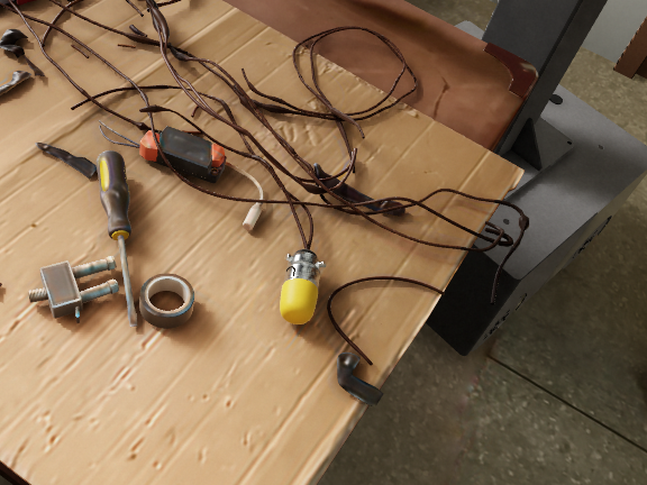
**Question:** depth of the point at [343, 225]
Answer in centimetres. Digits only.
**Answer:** 68.4

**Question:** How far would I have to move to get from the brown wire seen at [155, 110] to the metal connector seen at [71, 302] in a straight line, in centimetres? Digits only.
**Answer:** 19.8

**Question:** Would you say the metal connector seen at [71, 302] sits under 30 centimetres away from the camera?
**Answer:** no

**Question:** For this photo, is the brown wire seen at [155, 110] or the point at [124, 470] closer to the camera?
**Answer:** point at [124, 470]

